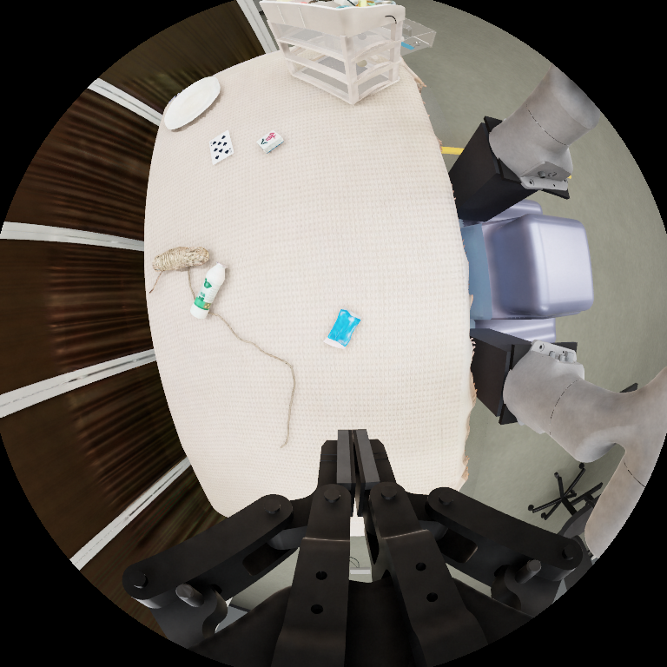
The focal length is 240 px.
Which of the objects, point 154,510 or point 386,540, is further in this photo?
point 154,510

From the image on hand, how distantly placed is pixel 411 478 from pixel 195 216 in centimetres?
74.3

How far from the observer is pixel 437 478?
0.435 m

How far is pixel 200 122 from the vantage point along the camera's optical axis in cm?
37.8

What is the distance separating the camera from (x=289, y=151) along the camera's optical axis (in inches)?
14.67

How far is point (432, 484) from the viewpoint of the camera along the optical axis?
1.441ft

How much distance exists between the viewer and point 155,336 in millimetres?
481

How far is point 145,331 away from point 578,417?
1.316 m

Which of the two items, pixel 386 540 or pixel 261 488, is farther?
pixel 261 488

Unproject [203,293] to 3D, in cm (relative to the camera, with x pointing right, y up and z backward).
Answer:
(-24.3, 7.4, -39.9)

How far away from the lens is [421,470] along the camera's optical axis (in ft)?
1.432

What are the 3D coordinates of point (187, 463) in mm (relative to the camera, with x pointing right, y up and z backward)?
(-646, -574, -813)

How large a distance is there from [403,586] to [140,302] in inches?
46.95

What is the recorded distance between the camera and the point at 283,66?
0.327 m

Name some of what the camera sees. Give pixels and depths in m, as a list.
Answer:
- white drawer organizer (358, 83): 0.275 m
- blue packet (349, 322): 0.397 m
- playing card (223, 140): 0.379 m
- white plate (177, 113): 0.375 m

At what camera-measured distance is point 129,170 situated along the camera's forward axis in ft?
1.610

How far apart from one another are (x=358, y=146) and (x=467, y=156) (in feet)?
1.020

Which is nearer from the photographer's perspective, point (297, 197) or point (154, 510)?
point (297, 197)
